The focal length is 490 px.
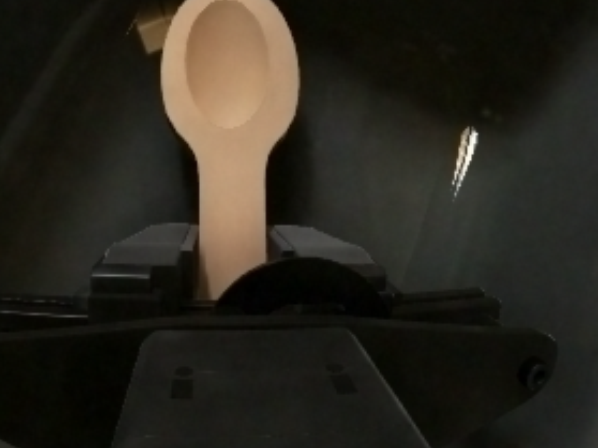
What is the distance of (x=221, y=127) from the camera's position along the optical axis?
4.55 inches

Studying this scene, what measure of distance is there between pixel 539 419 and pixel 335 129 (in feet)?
0.31

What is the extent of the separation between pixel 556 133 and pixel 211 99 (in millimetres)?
93

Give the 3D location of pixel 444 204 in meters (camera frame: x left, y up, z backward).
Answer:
(-0.044, 0.005, -0.144)

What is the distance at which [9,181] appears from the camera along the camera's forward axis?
0.12 metres

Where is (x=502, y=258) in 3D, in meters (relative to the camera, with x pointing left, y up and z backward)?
(-0.054, -0.010, -0.124)

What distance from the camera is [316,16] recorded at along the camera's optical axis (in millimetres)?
146

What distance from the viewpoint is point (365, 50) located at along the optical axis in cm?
14.9

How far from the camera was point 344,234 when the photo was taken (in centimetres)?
13.9

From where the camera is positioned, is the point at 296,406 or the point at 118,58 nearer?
the point at 296,406

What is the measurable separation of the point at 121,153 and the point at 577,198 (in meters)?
0.12

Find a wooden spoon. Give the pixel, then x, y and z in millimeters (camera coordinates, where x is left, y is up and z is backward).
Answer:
(215, 28), at (21, 52, -123)

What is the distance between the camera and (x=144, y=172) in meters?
0.13

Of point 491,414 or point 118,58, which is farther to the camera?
point 118,58

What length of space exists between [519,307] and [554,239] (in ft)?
0.06

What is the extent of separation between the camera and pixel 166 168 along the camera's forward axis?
0.13 metres

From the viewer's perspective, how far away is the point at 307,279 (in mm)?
73

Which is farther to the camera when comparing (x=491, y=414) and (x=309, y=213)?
(x=309, y=213)
